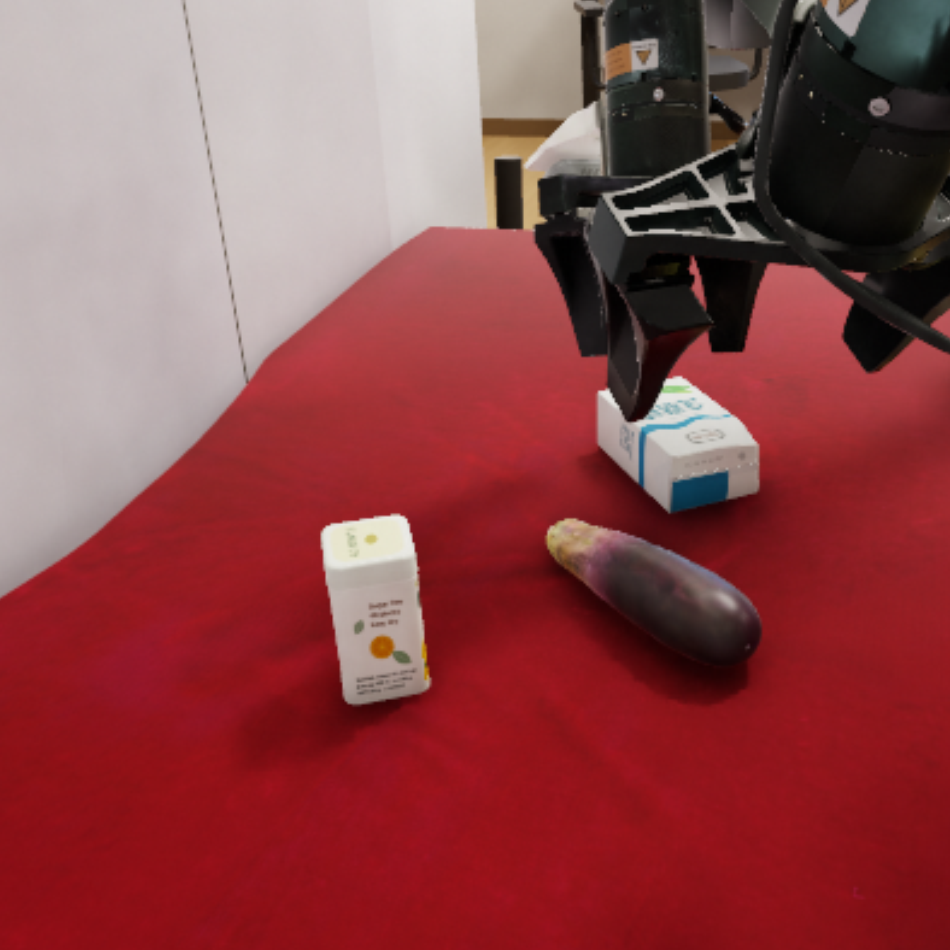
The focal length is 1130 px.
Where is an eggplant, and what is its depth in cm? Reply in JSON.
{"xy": [726, 640], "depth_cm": 54.5}
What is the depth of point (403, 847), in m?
0.473
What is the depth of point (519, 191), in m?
1.767
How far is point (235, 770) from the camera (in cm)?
51.8
